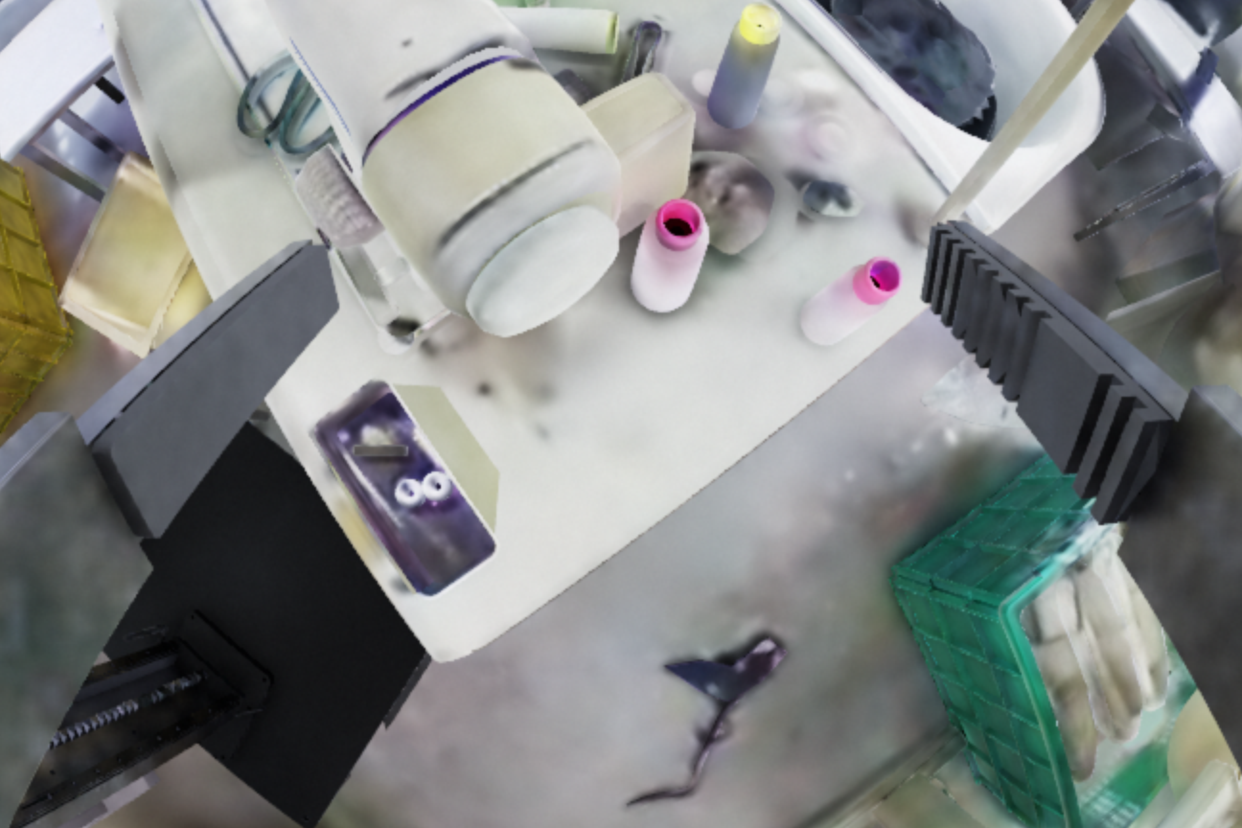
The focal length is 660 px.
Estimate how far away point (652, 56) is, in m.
0.463
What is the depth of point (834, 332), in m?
0.408
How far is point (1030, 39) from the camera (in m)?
0.564
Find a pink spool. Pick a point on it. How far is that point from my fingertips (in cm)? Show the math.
Where the fingertips would meet: pixel (627, 258), depth ≈ 9.5 cm
Pink spool: pixel (669, 280), depth ≈ 37.7 cm
Ahead = object depth − fingertip depth = 37.7 − 9.5 = 28.2 cm
Right of the fingertips ≈ 2.9 cm
Down from the fingertips ≈ -4.5 cm
Total distance = √(ahead² + right² + down²) = √(28.2² + 2.9² + (-4.5)²) = 28.7 cm
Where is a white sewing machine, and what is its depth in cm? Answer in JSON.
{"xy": [464, 91], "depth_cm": 24.2}
